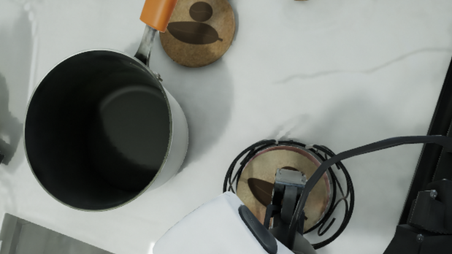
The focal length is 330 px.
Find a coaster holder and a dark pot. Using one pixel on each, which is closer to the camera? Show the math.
Coaster holder: at (350, 185), depth ≈ 30.8 cm
Dark pot: at (90, 106), depth ≈ 44.9 cm
Comparison: 30.8 < 44.9
Answer: coaster holder
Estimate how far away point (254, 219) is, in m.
0.199
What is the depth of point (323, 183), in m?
0.362
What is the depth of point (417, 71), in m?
0.367
